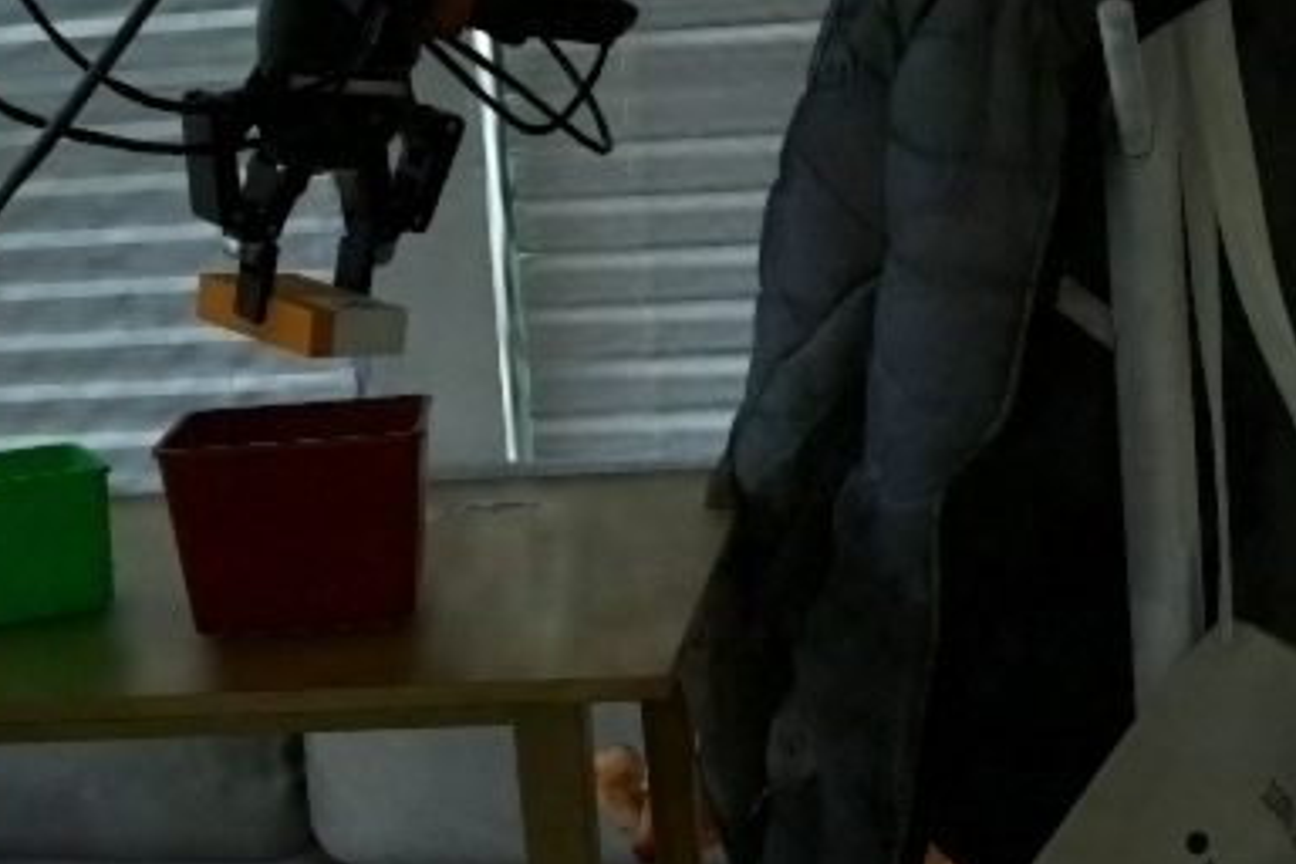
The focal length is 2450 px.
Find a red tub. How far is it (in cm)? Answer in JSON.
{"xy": [254, 504], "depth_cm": 117.4}
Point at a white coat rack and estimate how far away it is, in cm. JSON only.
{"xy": [1139, 261], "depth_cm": 128.6}
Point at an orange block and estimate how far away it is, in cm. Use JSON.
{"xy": [362, 332], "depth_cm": 110.5}
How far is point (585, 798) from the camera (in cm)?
112.0
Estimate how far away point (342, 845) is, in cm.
241.8
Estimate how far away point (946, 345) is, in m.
1.29
